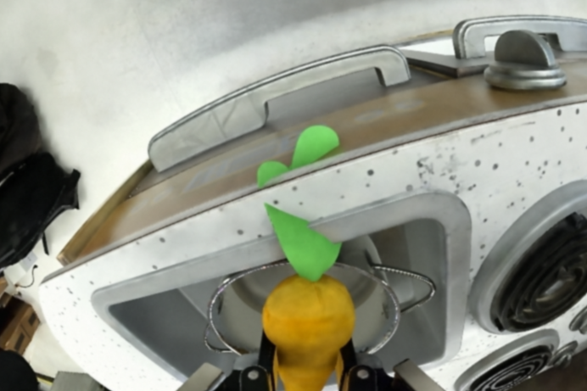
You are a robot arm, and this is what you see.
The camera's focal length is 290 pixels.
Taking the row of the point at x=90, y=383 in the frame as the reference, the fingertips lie above it.
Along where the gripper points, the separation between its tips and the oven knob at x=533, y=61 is 0.5in.
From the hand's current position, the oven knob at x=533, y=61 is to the right.
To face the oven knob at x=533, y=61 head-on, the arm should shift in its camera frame up.
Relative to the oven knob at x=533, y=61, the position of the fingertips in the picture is lower.
